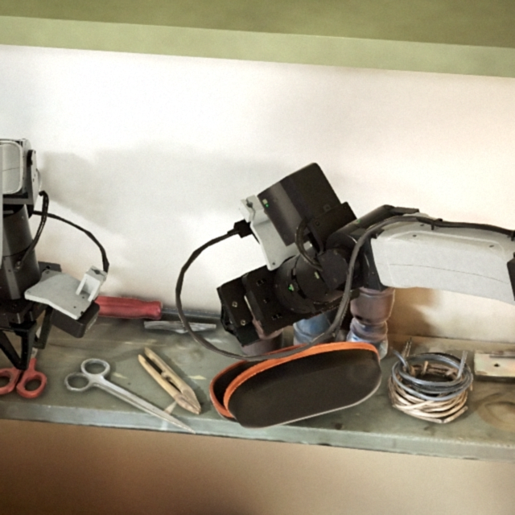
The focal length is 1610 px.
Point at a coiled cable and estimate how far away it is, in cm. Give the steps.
Pixel: (451, 388)
Endpoints: (392, 375), (472, 375)
Apparent size = 472 - 392 = 80 px
Physical size ≈ 9.1 cm
Distance = focal length · physical size / apparent size = 1610 · 9.1 / 80 = 183.1 cm
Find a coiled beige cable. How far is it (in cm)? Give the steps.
Pixel: (395, 398)
Endpoints: (389, 395), (467, 407)
Apparent size = √((467 - 389)² + (407 - 395)²) = 79 px
Physical size ≈ 9.0 cm
Distance = focal length · physical size / apparent size = 1610 · 9.0 / 79 = 183.4 cm
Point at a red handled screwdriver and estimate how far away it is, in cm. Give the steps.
Pixel: (113, 307)
Endpoints: (136, 318), (137, 299)
Apparent size = √((137 - 136)² + (318 - 299)²) = 19 px
Physical size ≈ 2.4 cm
Distance = focal length · physical size / apparent size = 1610 · 2.4 / 19 = 203.4 cm
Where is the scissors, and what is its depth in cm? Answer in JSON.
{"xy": [146, 406], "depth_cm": 184.0}
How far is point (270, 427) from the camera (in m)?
1.83
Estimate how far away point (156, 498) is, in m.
2.17
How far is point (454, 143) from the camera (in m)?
1.78
